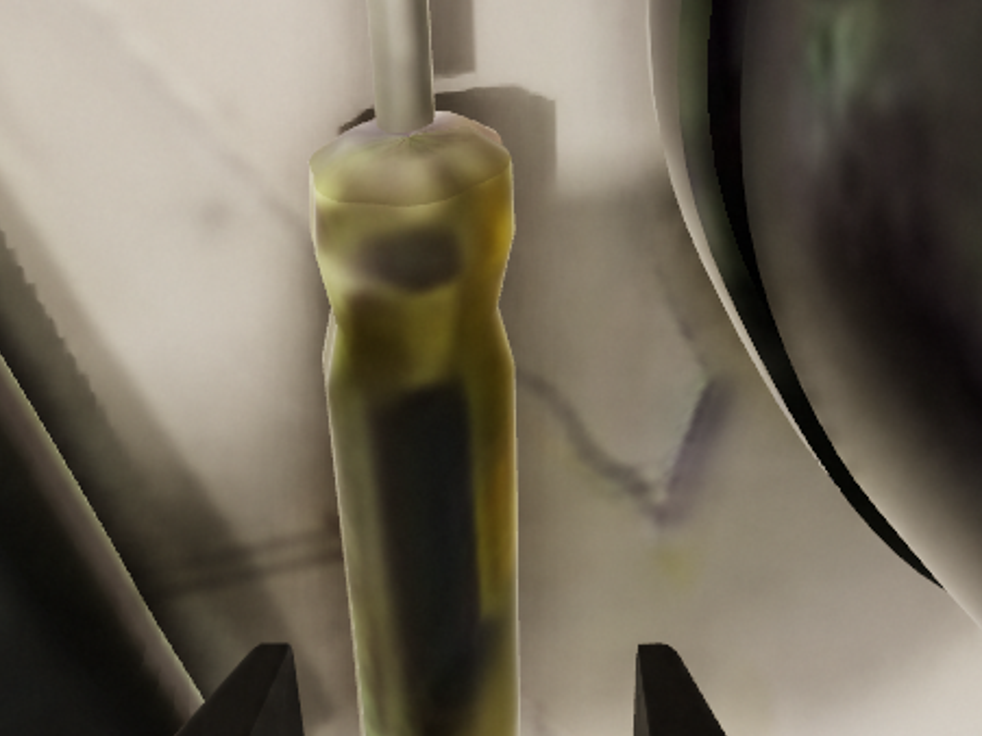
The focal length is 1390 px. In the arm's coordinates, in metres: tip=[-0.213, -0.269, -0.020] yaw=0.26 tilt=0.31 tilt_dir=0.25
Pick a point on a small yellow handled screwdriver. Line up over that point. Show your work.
Small yellow handled screwdriver: pixel (386, 384)
Going straight down, the gripper lands at: (415, 541)
Error right in the image ≈ -0.001 m
Error up in the image ≈ 0.019 m
Image right, in the arm's axes = (cos(yaw), sin(yaw)) = (cos(0.26), sin(0.26)) = (0.966, 0.257)
Image up, in the arm's axes = (-sin(yaw), cos(yaw)) = (-0.257, 0.966)
Move = error right · image right + error up · image up = -0.001 · (0.966, 0.257) + 0.019 · (-0.257, 0.966) = (-0.006, 0.018) m
New position = tip + move = (-0.213, -0.269) + (-0.006, 0.018) = (-0.219, -0.251) m
Distance to move = √((-0.006)² + 0.018²) = 0.019 m
Lined up to begin with (within 0.02 m)? 0.019 < 0.02, so yes
